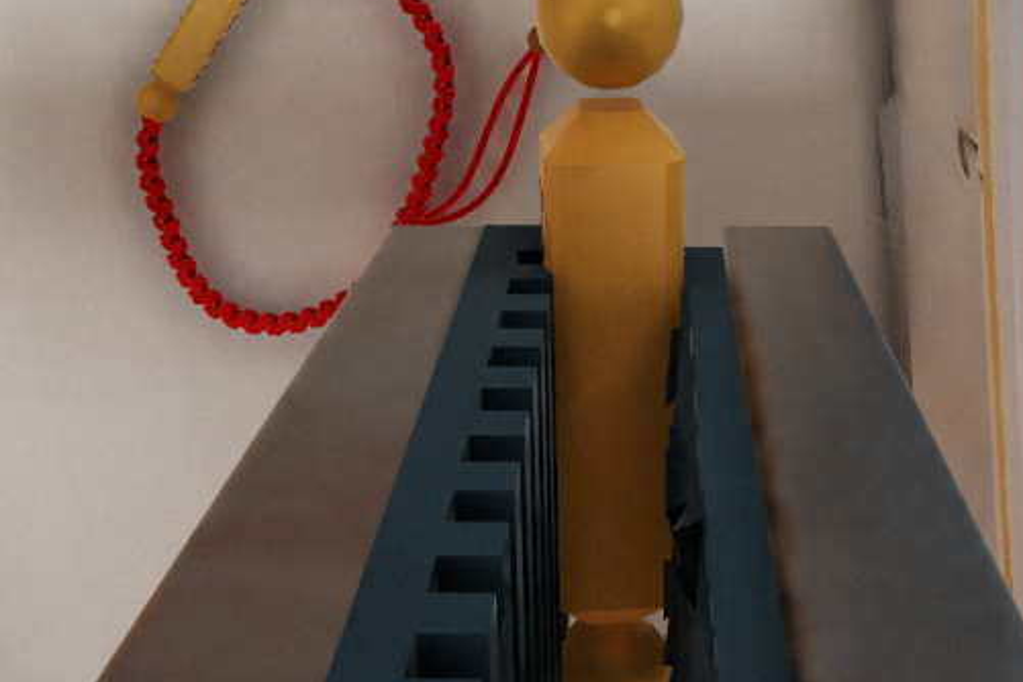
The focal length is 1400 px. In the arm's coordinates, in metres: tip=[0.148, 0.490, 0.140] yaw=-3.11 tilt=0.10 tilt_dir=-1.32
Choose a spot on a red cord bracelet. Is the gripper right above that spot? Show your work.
Red cord bracelet: at (207, 3)
Spot straight below the gripper: (655, 81)
Gap right in the image ~ -0.072 m
Gap up in the image ~ 0.012 m
Image right, in the arm's axes = (cos(yaw), sin(yaw)) = (cos(-3.11), sin(-3.11)) = (-1.000, -0.032)
Image up, in the arm's axes = (-sin(yaw), cos(yaw)) = (0.032, -1.000)
Move = gap right * image right + gap up * image up = -0.072 * (-1.000, -0.032) + 0.012 * (0.032, -1.000) = (0.072, -0.010) m
Target = tip + move = (0.148, 0.490) + (0.072, -0.010) = (0.220, 0.480) m
Length of the move = sqrt(0.072**2 + (-0.010)**2) = 0.073 m
Lined up (within 0.02 m)? 0.073 >= 0.02, so no
